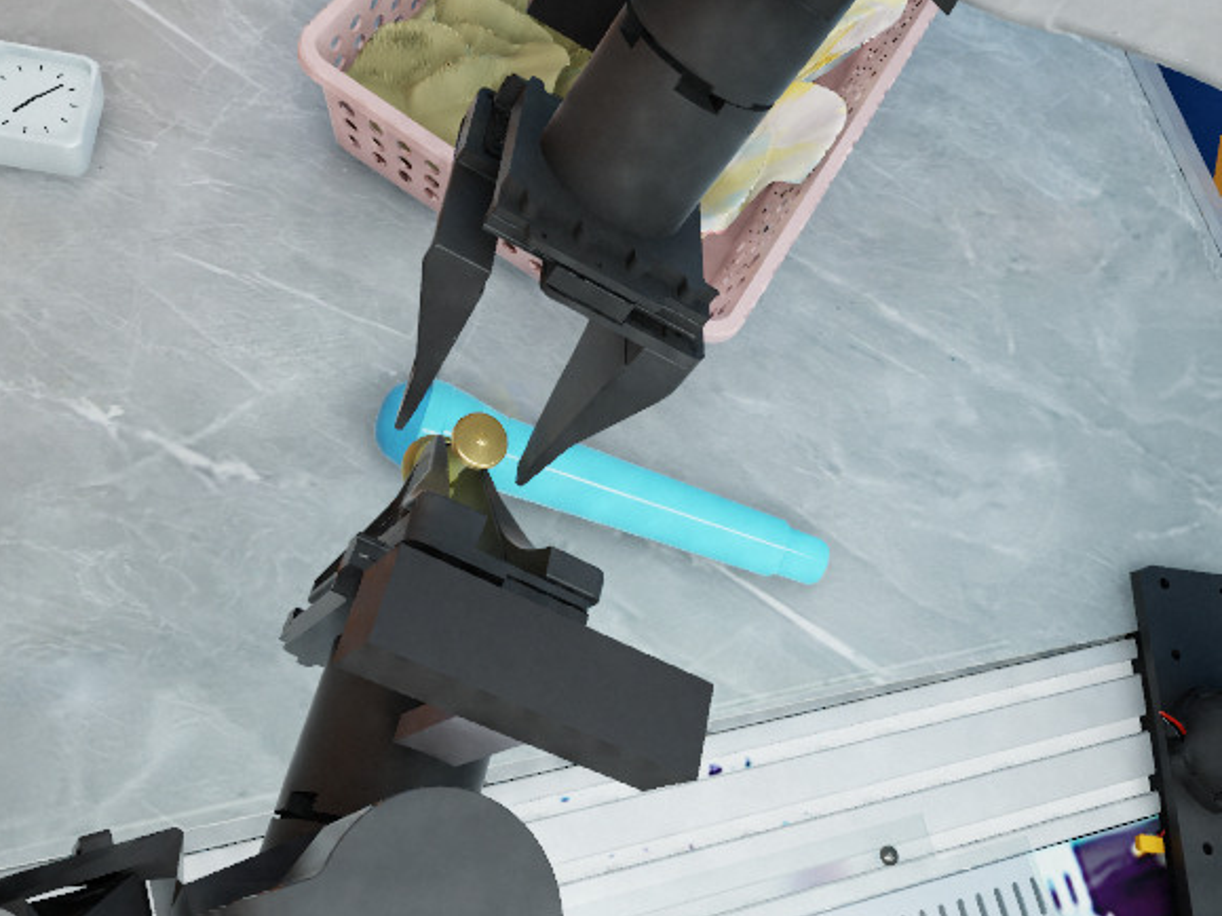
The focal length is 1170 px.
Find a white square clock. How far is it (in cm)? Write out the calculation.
Location: (60, 98)
Opposite edges: (21, 168), (43, 48)
Span in the image = √((43 − 21)² + (168 − 48)²) = 122 px
Physical span ≈ 6.2 cm
Depth = focal length × physical span / span in the image = 1170 × 6.2 / 122 = 59.5 cm
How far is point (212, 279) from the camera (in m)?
0.600
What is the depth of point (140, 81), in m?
0.634
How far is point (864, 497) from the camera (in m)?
0.646
